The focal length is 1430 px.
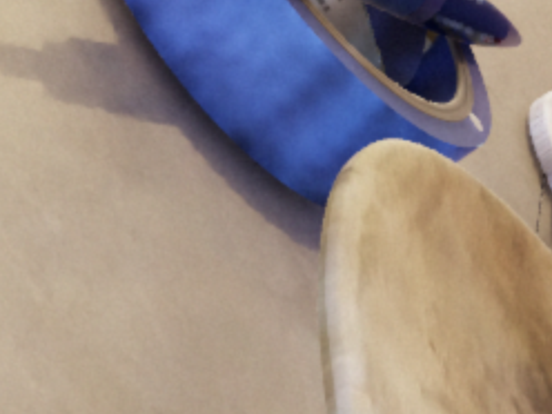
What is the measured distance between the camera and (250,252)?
0.777 feet

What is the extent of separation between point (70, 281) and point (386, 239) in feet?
0.25

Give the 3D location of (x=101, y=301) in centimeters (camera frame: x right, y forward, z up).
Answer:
(-2.4, 19.3, -1.3)

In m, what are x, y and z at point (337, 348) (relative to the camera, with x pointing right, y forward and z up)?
(0.005, 0.109, -0.011)

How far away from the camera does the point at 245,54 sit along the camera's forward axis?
246 mm

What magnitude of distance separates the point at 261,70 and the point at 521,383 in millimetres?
121

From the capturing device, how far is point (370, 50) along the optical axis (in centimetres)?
32.1

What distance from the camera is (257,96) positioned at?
24.9 centimetres

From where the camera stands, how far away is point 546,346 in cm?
14.3

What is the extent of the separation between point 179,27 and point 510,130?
177mm

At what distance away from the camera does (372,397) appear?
4.18 inches

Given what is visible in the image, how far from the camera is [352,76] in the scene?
0.25 meters

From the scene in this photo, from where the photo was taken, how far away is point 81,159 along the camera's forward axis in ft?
0.69

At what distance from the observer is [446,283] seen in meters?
0.13

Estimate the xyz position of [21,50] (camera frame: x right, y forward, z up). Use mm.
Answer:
(-39, 214, 24)
